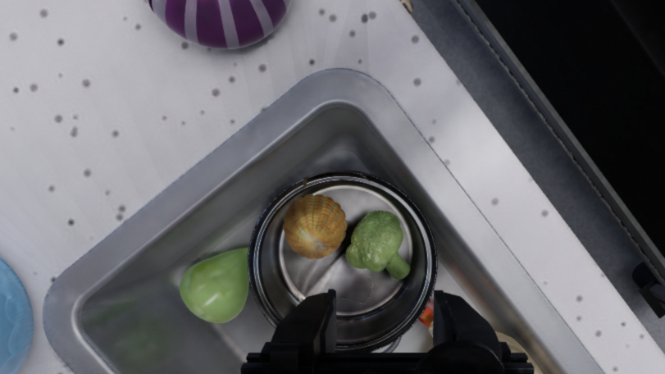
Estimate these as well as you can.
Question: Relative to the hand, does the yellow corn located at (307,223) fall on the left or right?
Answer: Left.

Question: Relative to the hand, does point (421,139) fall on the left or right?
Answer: Right.

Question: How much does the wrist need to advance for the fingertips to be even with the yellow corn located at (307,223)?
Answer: About 3.3 cm.

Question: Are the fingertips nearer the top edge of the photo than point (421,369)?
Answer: Yes.

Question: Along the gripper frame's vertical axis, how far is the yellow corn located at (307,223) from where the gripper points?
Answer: 3.4 cm up.

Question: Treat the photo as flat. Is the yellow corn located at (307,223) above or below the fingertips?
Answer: Above.

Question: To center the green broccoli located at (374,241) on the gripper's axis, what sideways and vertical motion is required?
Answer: 0.5 cm to the left, 2.3 cm up.

